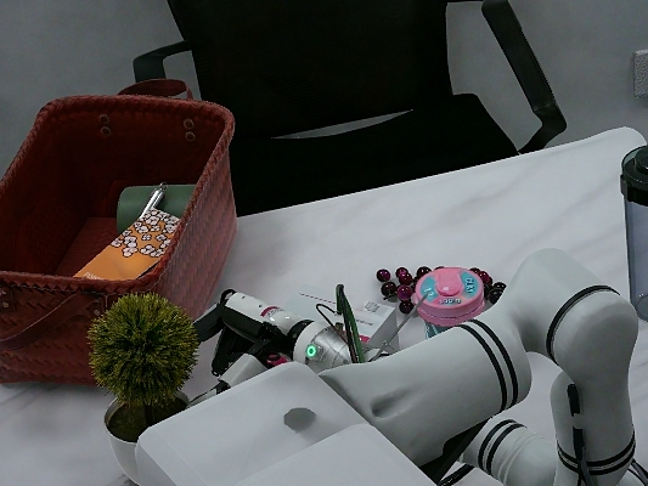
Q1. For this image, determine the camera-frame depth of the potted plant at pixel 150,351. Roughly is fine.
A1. 229 cm

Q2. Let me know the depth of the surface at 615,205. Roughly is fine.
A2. 275 cm

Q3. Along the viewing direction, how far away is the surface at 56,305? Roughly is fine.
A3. 249 cm

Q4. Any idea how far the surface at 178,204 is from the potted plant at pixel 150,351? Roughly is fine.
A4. 43 cm

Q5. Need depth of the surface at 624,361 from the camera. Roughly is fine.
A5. 191 cm

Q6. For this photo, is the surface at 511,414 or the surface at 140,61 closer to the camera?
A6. the surface at 511,414

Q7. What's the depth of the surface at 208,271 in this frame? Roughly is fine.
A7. 265 cm

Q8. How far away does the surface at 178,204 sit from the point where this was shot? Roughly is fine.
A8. 270 cm

